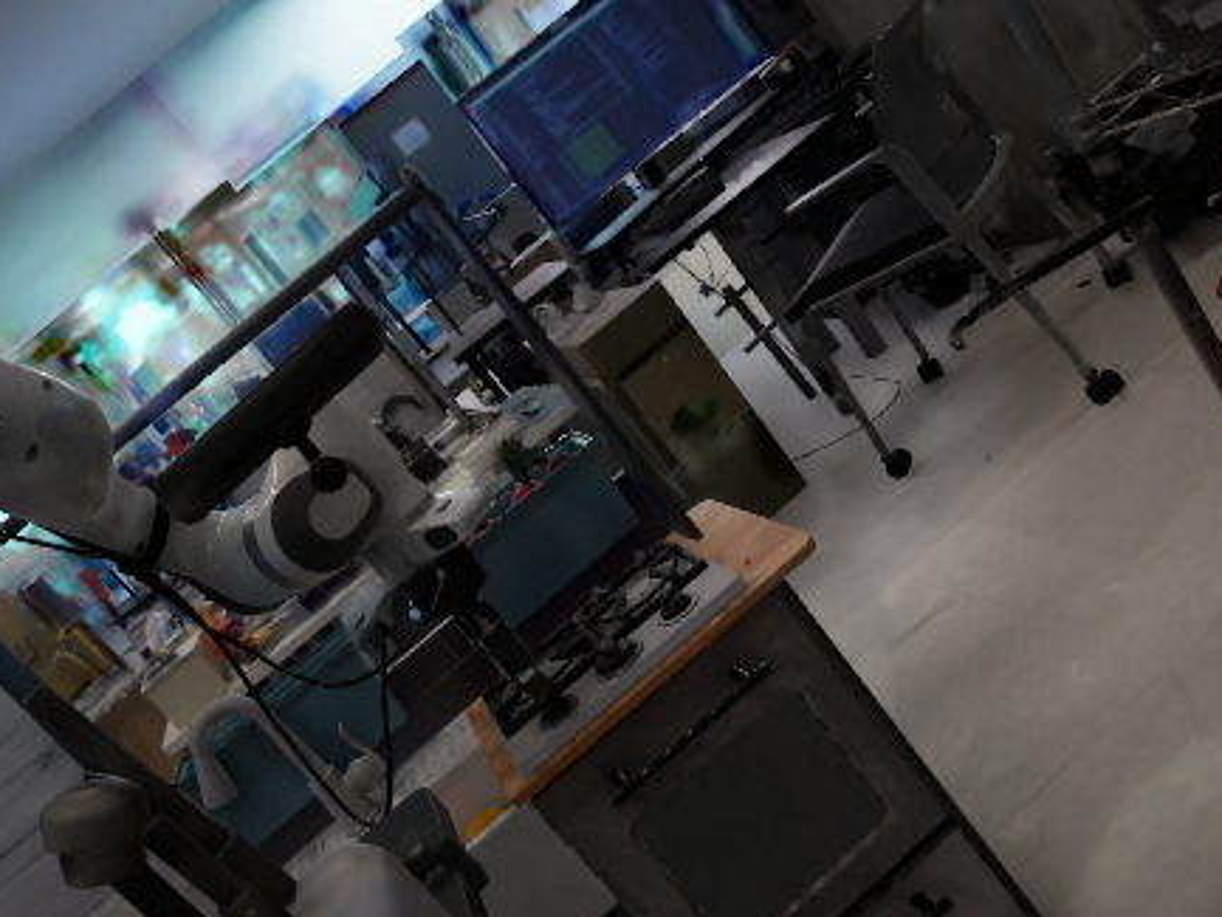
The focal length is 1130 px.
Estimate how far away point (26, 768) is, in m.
1.22
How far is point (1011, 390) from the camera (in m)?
2.46
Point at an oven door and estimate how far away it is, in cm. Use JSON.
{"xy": [743, 799], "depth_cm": 115.8}
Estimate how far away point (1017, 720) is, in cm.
159.8
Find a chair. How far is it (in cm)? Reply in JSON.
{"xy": [912, 111], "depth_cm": 212.8}
